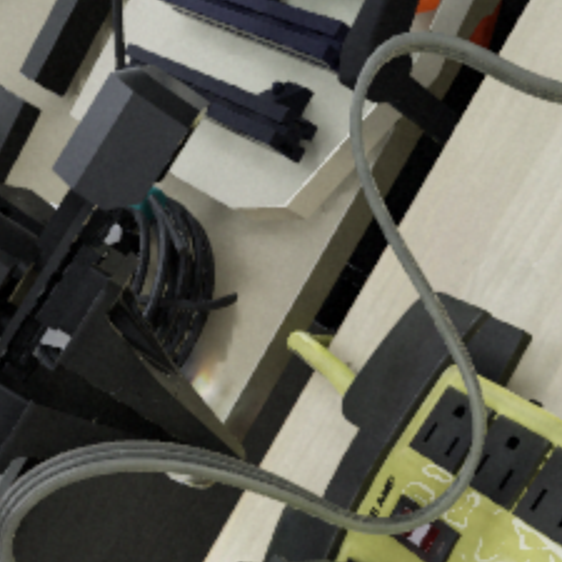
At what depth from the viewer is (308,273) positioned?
0.592 metres

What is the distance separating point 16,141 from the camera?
3.034ft

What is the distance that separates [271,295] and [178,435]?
25.6cm

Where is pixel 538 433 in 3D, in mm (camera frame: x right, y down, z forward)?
(87, 52, 373)

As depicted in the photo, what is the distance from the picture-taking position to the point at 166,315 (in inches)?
24.12

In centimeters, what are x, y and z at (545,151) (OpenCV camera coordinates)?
(11.2, -5.4, 47.5)

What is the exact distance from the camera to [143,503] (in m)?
2.029

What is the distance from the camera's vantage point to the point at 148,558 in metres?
1.953

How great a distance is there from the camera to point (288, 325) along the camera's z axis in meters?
0.596

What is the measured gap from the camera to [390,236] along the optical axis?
344 millimetres

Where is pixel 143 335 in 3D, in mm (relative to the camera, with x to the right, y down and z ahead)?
(-46, 19, 374)

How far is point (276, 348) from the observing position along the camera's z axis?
0.596 m

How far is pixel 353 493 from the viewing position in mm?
415

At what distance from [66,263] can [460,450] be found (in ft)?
0.491
